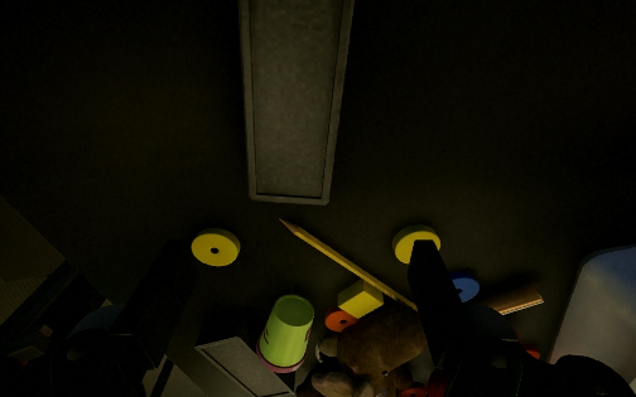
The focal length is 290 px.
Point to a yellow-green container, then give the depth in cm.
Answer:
(283,329), 24.4 cm

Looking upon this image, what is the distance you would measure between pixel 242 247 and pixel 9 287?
1.843 metres

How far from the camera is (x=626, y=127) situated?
0.598ft

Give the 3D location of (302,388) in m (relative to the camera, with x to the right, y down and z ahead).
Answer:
(-0.018, 0.216, 0.328)

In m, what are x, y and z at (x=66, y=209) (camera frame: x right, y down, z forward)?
(-0.189, 0.009, 0.217)

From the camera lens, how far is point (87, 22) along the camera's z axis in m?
0.149

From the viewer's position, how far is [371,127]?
18.2cm

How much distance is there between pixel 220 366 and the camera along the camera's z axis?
292 millimetres

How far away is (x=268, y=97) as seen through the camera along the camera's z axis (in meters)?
0.145

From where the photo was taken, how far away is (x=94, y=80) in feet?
0.542

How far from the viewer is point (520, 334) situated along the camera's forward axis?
31.3 centimetres

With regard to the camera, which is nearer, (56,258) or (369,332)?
(369,332)

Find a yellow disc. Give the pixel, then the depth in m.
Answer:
(211, 252), 0.229 m

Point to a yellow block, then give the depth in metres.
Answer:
(362, 291), 0.247 metres

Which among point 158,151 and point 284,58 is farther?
point 158,151

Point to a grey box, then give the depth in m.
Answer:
(290,109), 0.148 m

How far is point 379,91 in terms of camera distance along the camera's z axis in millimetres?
169

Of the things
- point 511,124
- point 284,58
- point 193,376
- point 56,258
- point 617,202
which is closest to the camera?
point 284,58

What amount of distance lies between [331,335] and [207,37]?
0.278 m

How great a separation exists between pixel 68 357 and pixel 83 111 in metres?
0.163
